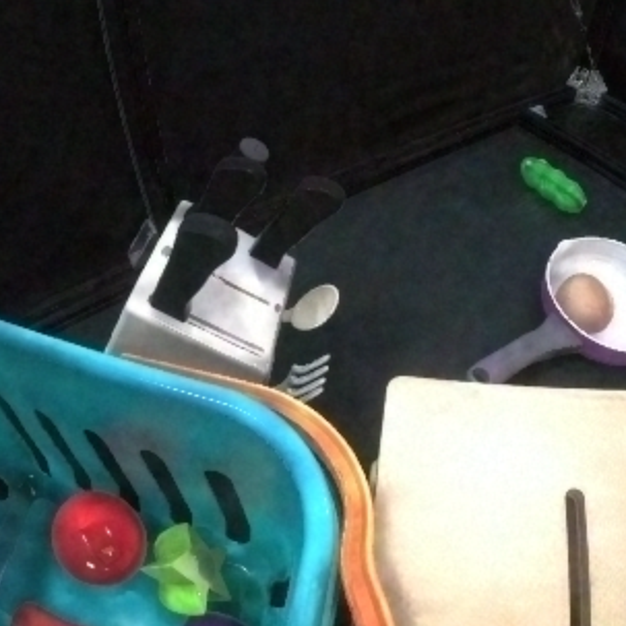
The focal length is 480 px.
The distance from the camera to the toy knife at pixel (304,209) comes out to twenty centimetres.
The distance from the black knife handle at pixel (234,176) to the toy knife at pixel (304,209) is four centimetres.
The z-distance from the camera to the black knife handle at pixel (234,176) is seventeen centimetres.
